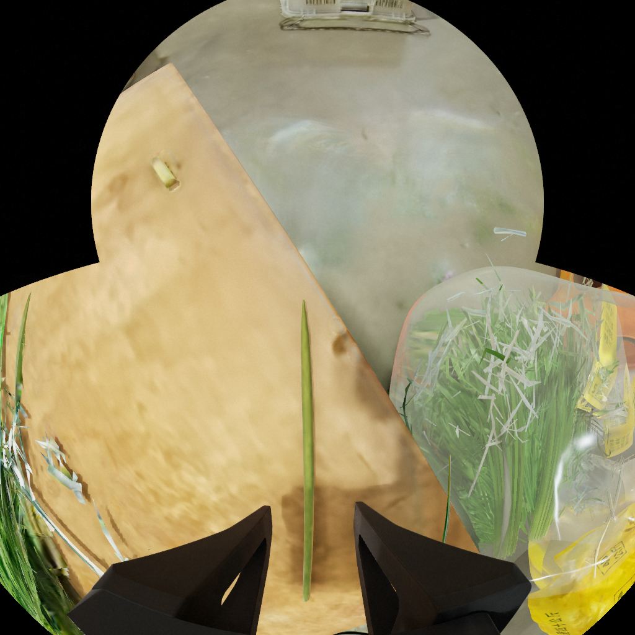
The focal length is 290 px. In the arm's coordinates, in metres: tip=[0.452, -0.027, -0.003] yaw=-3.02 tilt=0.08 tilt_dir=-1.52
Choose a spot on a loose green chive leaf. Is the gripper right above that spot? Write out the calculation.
Loose green chive leaf: at (308, 524)
Going straight down, the gripper lands at: (312, 499)
Offset right in the picture ≈ -0.003 m
Offset up in the picture ≈ -0.015 m
Picture right, in the arm's axes = (cos(yaw), sin(yaw)) = (cos(-3.02), sin(-3.02)) = (-0.993, -0.121)
Picture up, in the arm's axes = (-sin(yaw), cos(yaw)) = (0.121, -0.993)
Move = offset right × picture right + offset up × picture up = -0.003 × (-0.993, -0.121) + (-0.015) × (0.121, -0.993) = (0.001, 0.015) m
Target = tip + move = (0.452, -0.027) + (0.001, 0.015) = (0.453, -0.012) m
Length of the move = √(0.001² + 0.015²) = 0.015 m
Lined up (within 0.02 m)? 0.015 < 0.02, so yes
